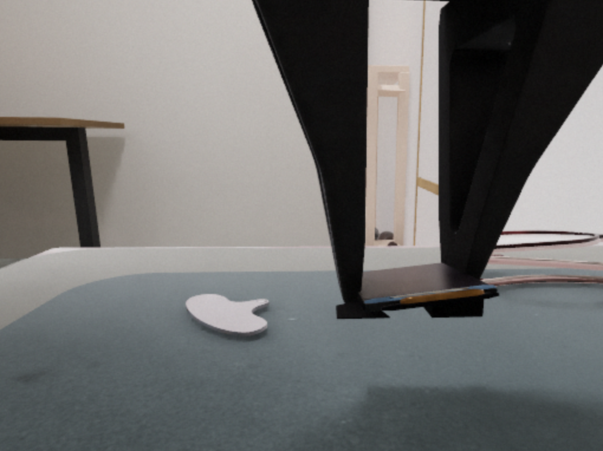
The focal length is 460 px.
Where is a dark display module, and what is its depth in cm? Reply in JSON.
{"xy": [460, 291], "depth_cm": 8.9}
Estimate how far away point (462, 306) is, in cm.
9.5
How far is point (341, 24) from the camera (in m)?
0.07
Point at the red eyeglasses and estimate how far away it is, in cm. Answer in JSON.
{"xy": [507, 244], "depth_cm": 18.1}
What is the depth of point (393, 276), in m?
0.11
